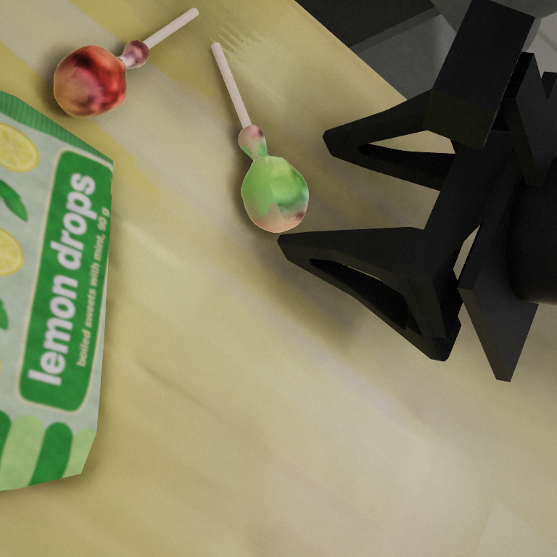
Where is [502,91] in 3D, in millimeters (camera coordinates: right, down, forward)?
(74, -61, 465)

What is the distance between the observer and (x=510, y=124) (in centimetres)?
48.2

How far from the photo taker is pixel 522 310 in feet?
1.809

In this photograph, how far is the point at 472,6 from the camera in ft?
1.574

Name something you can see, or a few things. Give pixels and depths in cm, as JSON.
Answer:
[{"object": "green lollipop", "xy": [263, 193], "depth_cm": 58.1}, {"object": "red lollipop", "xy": [98, 90], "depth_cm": 53.6}]

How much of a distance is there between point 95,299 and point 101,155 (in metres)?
0.059

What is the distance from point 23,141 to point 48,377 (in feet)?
0.298

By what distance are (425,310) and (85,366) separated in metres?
0.130

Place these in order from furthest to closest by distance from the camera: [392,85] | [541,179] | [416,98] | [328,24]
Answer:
[392,85] → [328,24] → [416,98] → [541,179]

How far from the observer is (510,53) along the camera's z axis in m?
0.472

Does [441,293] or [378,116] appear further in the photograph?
[378,116]

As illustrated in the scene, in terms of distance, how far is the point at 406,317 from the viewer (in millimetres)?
569

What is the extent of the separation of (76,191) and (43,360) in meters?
0.068

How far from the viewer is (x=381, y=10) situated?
35.08 inches

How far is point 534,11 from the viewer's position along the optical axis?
801 mm

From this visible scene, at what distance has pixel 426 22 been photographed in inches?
44.66

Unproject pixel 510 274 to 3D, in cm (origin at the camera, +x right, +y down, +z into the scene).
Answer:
(8.7, -0.1, 53.0)

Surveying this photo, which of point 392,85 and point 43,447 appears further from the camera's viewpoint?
point 392,85
